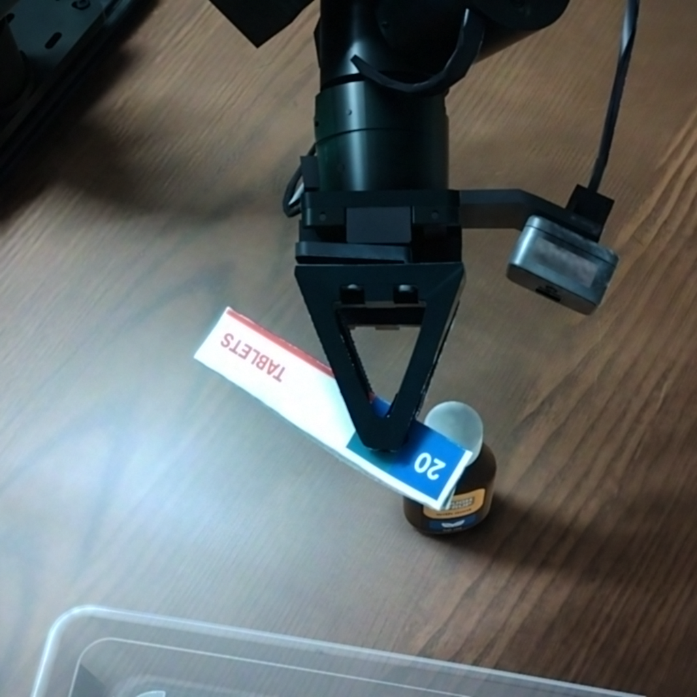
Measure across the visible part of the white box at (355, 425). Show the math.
Physical size ≈ 11.7 cm
Endpoints: (207, 337), (455, 485)
Size in the image = √((455 - 207)² + (485 - 337)²) = 289 px
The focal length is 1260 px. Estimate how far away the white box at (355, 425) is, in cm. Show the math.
Depth = focal length · physical size / size in the image = 1260 · 11.7 / 289 = 51.0 cm
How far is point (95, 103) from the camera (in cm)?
89.5
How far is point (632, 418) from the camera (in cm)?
76.3
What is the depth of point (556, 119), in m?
0.87
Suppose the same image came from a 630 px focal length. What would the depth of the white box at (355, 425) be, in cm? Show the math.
Depth = focal length · physical size / size in the image = 630 · 11.7 / 289 = 25.5 cm
